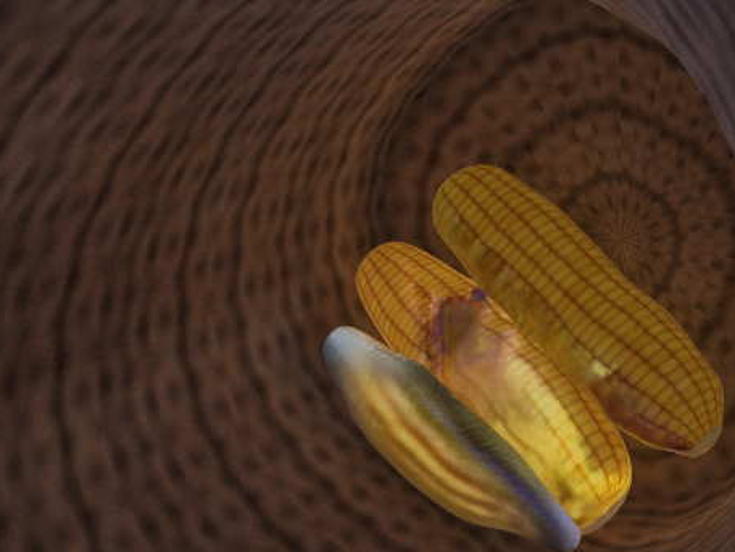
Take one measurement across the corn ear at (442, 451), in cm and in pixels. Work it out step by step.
Physical size: about 4.1 cm
Edges: (412, 484), (477, 414)
Size in pixels = sqrt((477 - 412)^2 + (484 - 414)^2) = 96 px
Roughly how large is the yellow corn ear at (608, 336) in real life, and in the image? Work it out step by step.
Physical size: about 16.6 cm
Edges: (452, 174), (713, 445)
Size in pixels = sqrt((713 - 452)^2 + (445 - 174)^2) = 376 px
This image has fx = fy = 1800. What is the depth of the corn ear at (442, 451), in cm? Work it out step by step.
Distance from the camera = focal length * physical size / size in pixels = 1800 * 4.1 / 96 = 76.9 cm
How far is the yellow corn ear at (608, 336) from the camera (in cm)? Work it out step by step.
Distance from the camera = focal length * physical size / size in pixels = 1800 * 16.6 / 376 = 79.5 cm
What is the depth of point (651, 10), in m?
0.414
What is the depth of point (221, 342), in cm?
77.9
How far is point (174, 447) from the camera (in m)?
0.737
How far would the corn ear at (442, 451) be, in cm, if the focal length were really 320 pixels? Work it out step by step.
Distance from the camera = focal length * physical size / size in pixels = 320 * 4.1 / 96 = 13.7 cm
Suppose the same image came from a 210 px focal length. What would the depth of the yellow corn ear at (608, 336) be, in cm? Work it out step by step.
Distance from the camera = focal length * physical size / size in pixels = 210 * 16.6 / 376 = 9.3 cm
